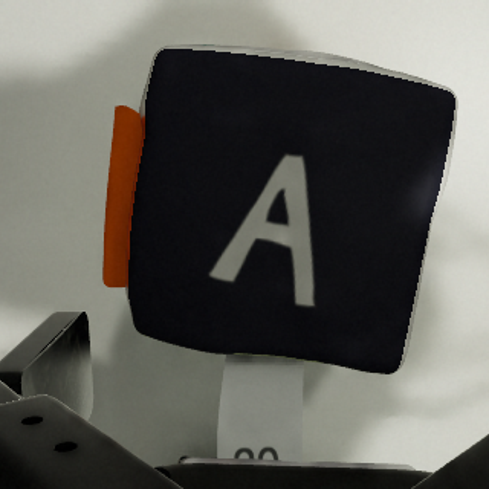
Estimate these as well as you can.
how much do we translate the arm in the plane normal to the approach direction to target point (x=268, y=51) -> Left 0.3 in, then up 2.5 in.
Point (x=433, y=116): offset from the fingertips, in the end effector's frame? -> Right 1.2 in, then up 1.8 in, then forward 1.2 in.
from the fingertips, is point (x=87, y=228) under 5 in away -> No.
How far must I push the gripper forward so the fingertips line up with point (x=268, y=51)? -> Around 1.3 in.
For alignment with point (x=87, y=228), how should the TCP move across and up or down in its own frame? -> Left 4.0 in, then down 0.4 in.
